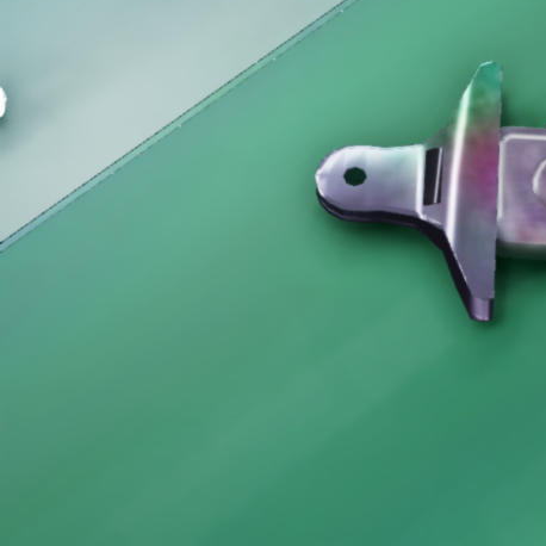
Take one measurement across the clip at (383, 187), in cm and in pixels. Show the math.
True span: about 4.8 cm
Edge pixels: (317, 185), (498, 192)
Span in pixels = sqrt((498 - 317)^2 + (192 - 185)^2) = 181 px
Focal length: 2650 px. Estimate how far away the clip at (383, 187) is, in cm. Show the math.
Depth = focal length * true span / span in pixels = 2650 * 4.8 / 181 = 70.3 cm
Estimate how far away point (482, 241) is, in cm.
68.0
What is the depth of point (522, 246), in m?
0.685
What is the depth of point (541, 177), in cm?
69.2
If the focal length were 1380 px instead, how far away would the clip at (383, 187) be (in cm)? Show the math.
Depth = focal length * true span / span in pixels = 1380 * 4.8 / 181 = 36.6 cm
